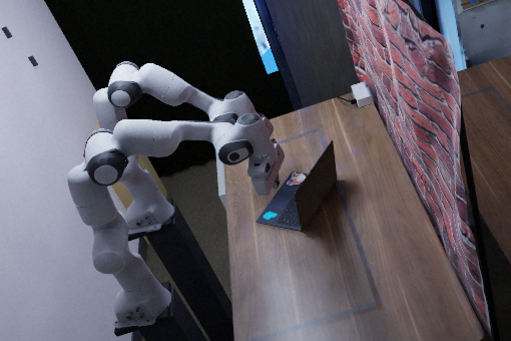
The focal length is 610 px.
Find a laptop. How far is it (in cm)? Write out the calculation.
Pixel: (290, 208)
Opposite edges: (279, 226), (333, 151)
Size in pixels = √((333 − 279)² + (226 − 151)²) = 92 px
Physical size ≈ 35.3 cm
Distance = focal length × physical size / size in pixels = 610 × 35.3 / 92 = 234.1 cm
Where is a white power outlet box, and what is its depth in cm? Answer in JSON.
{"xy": [362, 101], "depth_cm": 277.0}
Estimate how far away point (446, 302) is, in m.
1.838
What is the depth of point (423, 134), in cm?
186.1
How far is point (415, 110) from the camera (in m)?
1.798
